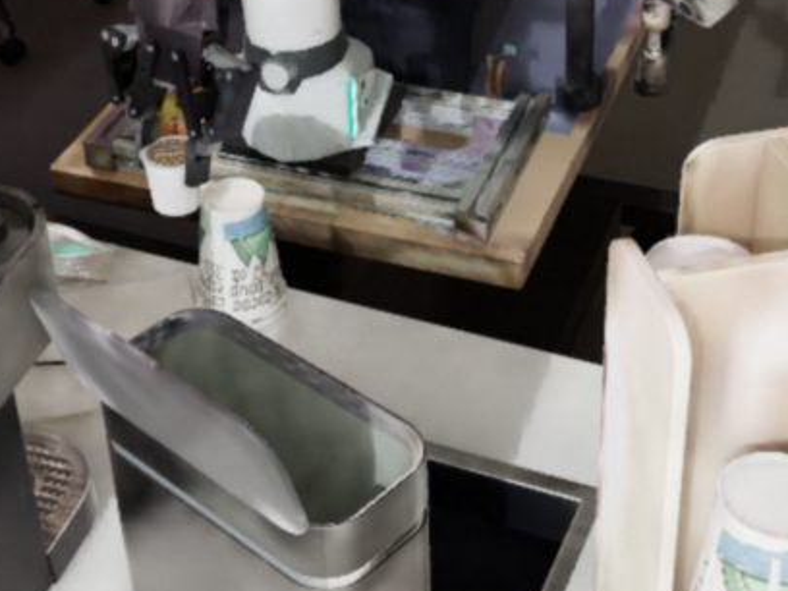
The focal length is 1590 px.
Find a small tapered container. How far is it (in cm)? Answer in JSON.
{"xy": [159, 165], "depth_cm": 117.2}
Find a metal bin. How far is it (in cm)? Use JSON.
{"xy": [269, 543], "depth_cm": 102.3}
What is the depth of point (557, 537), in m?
1.31
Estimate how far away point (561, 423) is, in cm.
136.1
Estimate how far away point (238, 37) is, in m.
2.23
